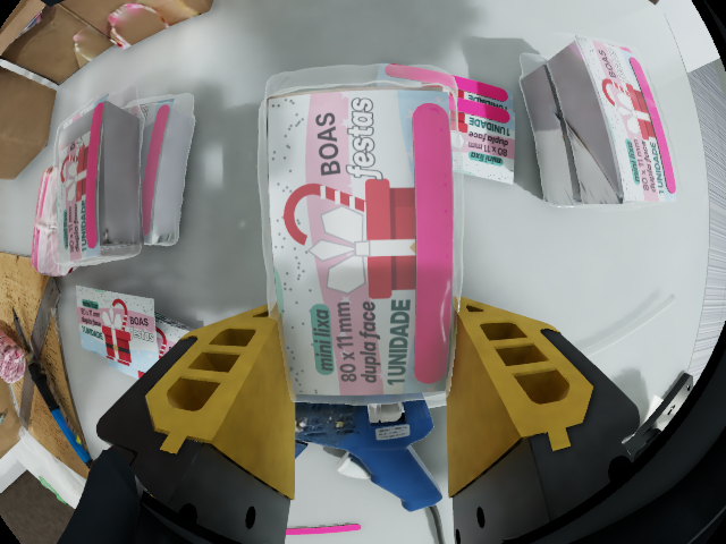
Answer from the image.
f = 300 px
The bagged card pack @ [337, 269] is approximately 0.052 meters in width.
The camera's distance to the card @ [116, 320] comes out to 0.157 meters.
Ranking the metal ruler @ [47, 299] and the bagged card pack @ [337, 269] by depth, the farther comes out as the metal ruler.
The estimated distance from the metal ruler @ [47, 299] to the bagged pack @ [635, 162] is 0.439 meters.
As the crow flies, the bagged card pack @ [337, 269] to the card @ [116, 320] is 0.186 meters.
